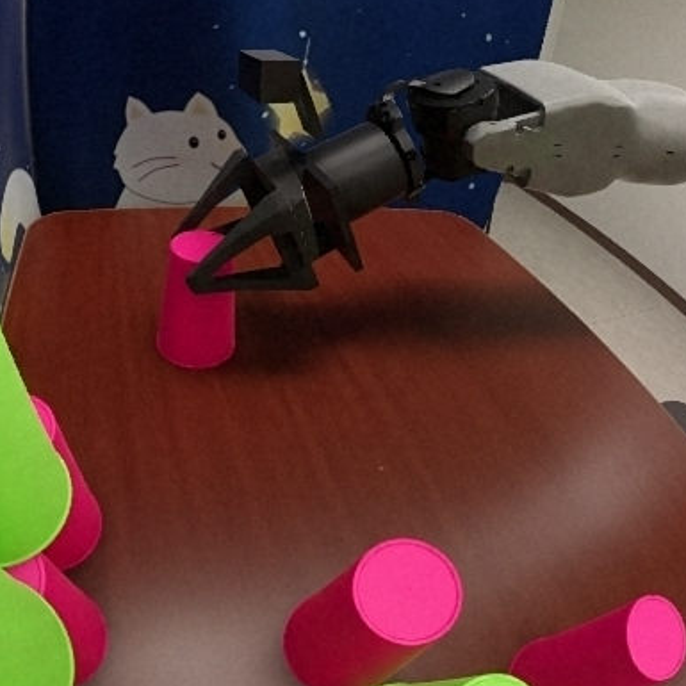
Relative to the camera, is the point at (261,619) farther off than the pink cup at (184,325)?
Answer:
No.
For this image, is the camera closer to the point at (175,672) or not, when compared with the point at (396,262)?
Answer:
Yes.
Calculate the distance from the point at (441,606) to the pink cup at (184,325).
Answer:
Straight line: 0.230 m.
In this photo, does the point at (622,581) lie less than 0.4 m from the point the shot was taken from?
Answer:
Yes.
